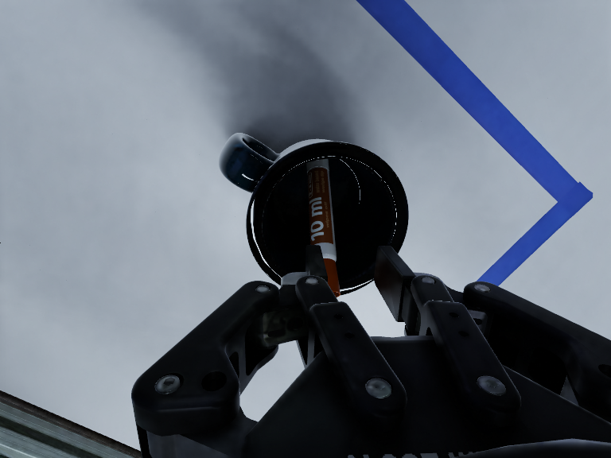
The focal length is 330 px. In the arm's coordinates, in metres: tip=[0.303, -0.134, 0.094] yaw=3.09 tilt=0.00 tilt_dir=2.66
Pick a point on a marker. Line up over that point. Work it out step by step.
Marker: pixel (321, 199)
Going straight down, the gripper lands at: (331, 227)
Gap right in the image ≈ -0.007 m
Gap up in the image ≈ 0.017 m
Image right, in the arm's axes = (cos(yaw), sin(yaw)) = (cos(3.09), sin(3.09)) = (-0.999, 0.052)
Image up, in the arm's axes = (-sin(yaw), cos(yaw)) = (-0.052, -0.999)
Move = gap right · image right + gap up · image up = -0.007 · (-0.999, 0.052) + 0.017 · (-0.052, -0.999) = (0.006, -0.017) m
Target = tip + move = (0.303, -0.134) + (0.006, -0.017) = (0.309, -0.151) m
Distance to move = √(0.006² + (-0.017)²) = 0.018 m
Lined up to begin with (within 0.02 m)? 0.018 < 0.02, so yes
